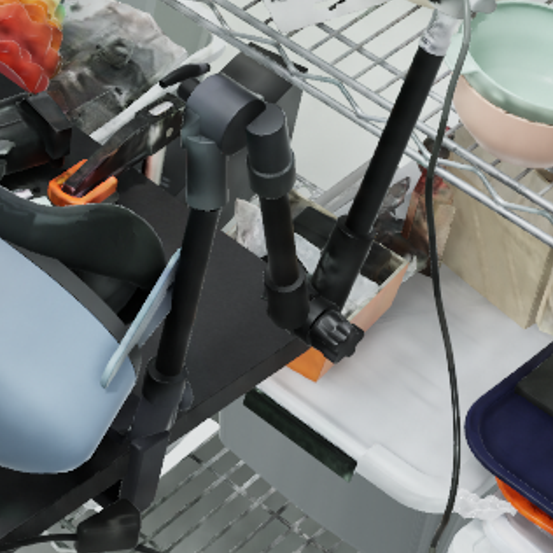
the virtual reality headset at pixel x=51, y=303 z distance from camera: 1.33m.
pixel x=140, y=196 vs pixel x=140, y=272 farther: Pixel x=140, y=196.
depth to pixel x=60, y=203: 1.56m.
spatial distance pixel x=60, y=203 to the virtual reality headset at pixel x=51, y=303: 0.25m.
pixel x=27, y=170/pixel x=429, y=109 farther from lens: Pixel x=429, y=109.
pixel x=175, y=392 distance from viewpoint: 1.42m.
Euclidean pixel x=137, y=392–pixel x=27, y=170: 0.18m.
